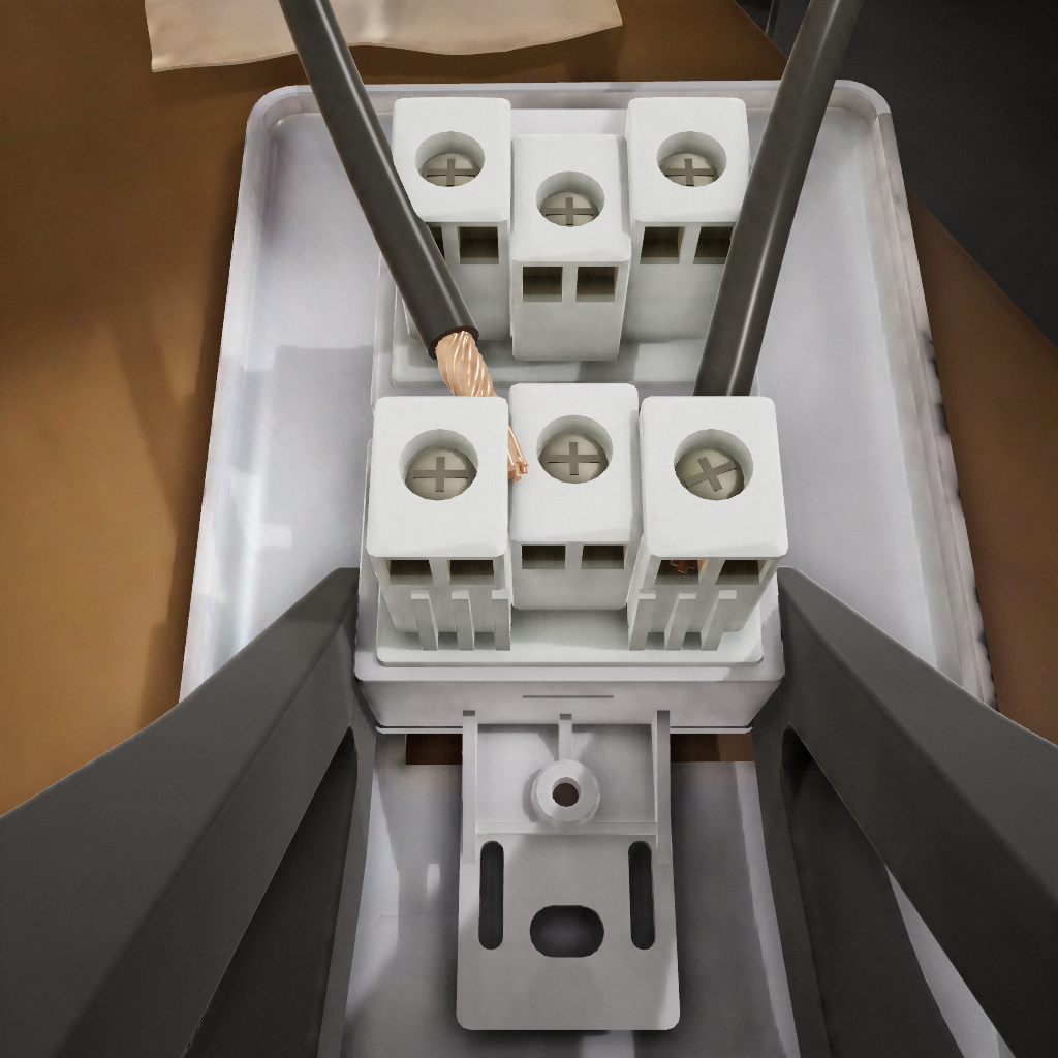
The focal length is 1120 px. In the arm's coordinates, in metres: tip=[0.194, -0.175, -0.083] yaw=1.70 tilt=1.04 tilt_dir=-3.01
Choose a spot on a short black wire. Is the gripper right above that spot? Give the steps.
Short black wire: pixel (344, 85)
Where the gripper would land: (561, 664)
Offset right in the picture ≈ -0.018 m
Offset up in the picture ≈ 0.034 m
Picture right, in the arm's axes = (cos(yaw), sin(yaw)) = (cos(1.70), sin(1.70)) = (-0.129, 0.992)
Picture up, in the arm's axes = (-sin(yaw), cos(yaw)) = (-0.992, -0.129)
Move = offset right · picture right + offset up · picture up = -0.018 · (-0.129, 0.992) + 0.034 · (-0.992, -0.129) = (-0.031, -0.022) m
Goal = tip + move = (0.194, -0.175) + (-0.031, -0.022) = (0.163, -0.197) m
Length of the move = √((-0.031)² + (-0.022)²) = 0.038 m
Lined up (within 0.02 m)? 0.038 ≥ 0.02, so no
